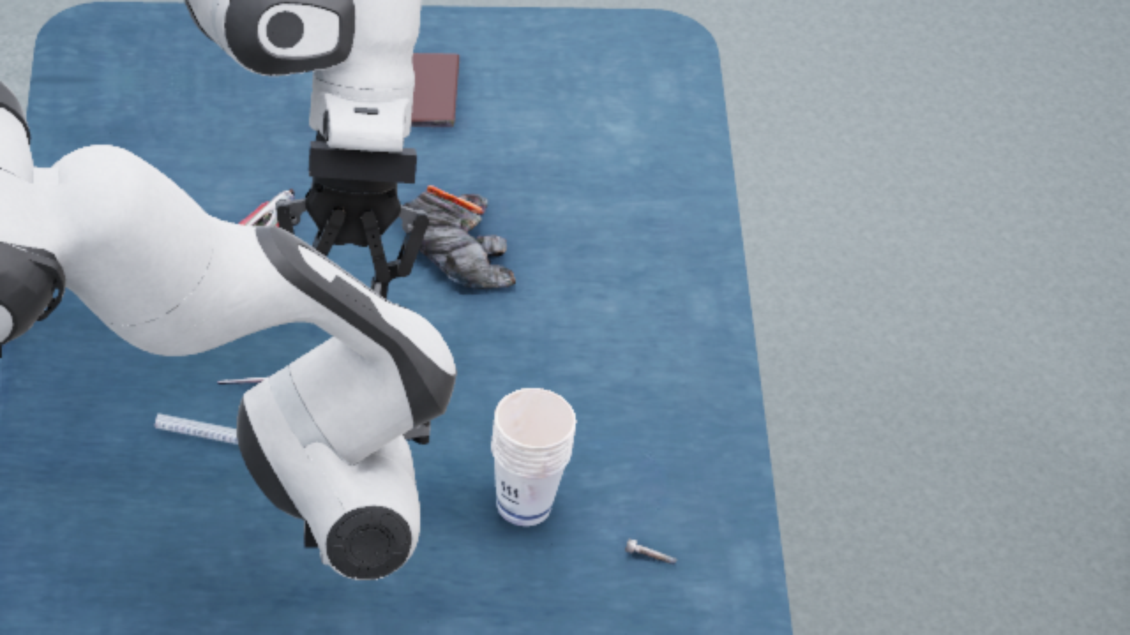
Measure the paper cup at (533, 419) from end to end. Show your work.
Physical size ≈ 7.4 cm
Endpoints: (494, 419), (575, 419)
Size in the image = 575 - 494 = 81 px
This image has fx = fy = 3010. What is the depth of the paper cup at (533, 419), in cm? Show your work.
Distance = focal length * physical size / size in the image = 3010 * 7.4 / 81 = 275.0 cm
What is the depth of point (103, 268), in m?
2.143
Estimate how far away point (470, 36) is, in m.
3.315
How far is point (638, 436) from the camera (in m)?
2.928
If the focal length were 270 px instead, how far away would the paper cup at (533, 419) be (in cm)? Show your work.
Distance = focal length * physical size / size in the image = 270 * 7.4 / 81 = 24.7 cm
